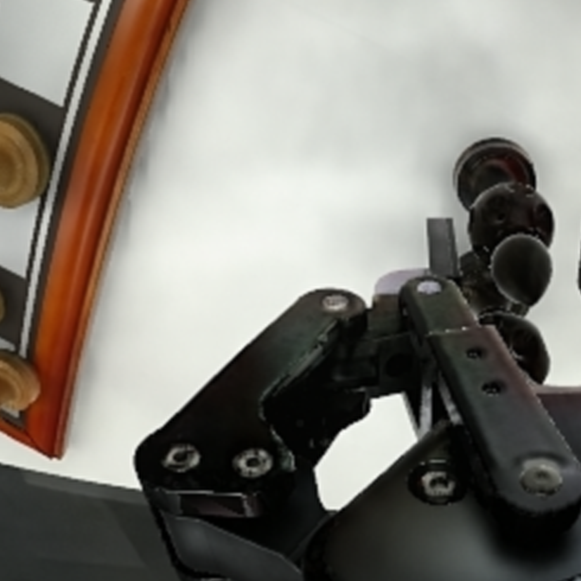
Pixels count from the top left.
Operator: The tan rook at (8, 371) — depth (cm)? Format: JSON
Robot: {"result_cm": 26.8}
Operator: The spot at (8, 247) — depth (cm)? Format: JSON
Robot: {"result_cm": 24.7}
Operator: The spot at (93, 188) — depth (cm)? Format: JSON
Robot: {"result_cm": 22.6}
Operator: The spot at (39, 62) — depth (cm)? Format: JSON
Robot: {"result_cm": 20.6}
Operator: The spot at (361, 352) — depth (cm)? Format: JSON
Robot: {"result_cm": 12.0}
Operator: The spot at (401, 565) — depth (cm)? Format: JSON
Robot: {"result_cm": 7.0}
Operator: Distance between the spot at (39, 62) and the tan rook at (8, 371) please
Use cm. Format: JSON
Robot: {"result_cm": 13.7}
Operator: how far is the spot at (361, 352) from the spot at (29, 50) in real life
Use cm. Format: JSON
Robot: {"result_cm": 16.8}
